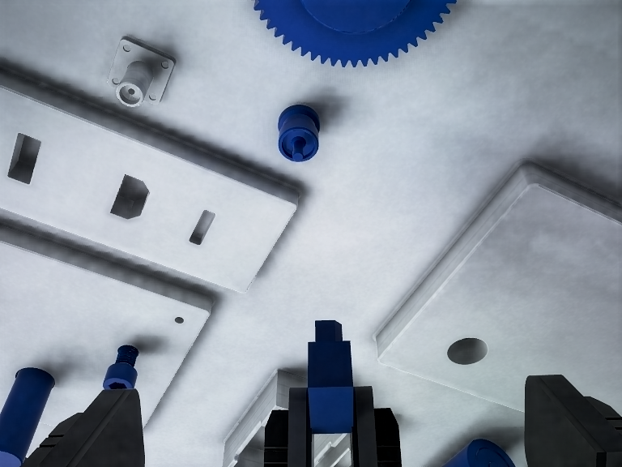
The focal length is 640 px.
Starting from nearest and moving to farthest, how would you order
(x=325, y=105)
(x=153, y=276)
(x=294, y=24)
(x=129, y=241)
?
(x=294, y=24) → (x=325, y=105) → (x=129, y=241) → (x=153, y=276)

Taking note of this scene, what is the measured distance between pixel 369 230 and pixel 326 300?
4.1 cm

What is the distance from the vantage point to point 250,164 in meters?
0.229

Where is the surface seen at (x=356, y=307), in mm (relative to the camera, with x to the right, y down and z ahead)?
(20, 32, 275)

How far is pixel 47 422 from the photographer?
31.3cm

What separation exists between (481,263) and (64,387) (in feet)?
0.638

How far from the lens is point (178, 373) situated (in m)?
0.303

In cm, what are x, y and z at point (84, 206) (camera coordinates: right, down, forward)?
(-8.1, -1.0, 23.1)

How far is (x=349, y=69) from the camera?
207 millimetres

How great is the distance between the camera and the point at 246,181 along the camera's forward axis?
0.226 m

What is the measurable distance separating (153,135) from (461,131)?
4.14 inches

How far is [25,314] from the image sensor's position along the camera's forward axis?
0.872 feet

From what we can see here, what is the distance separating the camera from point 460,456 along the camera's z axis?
0.326 metres

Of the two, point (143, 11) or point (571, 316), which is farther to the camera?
point (571, 316)

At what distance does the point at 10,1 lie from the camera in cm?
19.3

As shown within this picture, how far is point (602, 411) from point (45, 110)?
180 millimetres

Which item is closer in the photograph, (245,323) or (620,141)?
(620,141)

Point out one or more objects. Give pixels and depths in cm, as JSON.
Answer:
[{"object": "blue stepped cylinder", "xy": [294, 148], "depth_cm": 20.4}, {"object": "blue rectangular block", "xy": [330, 415], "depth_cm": 17.8}, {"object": "blue socket-head screw", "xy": [125, 358], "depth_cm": 27.3}]
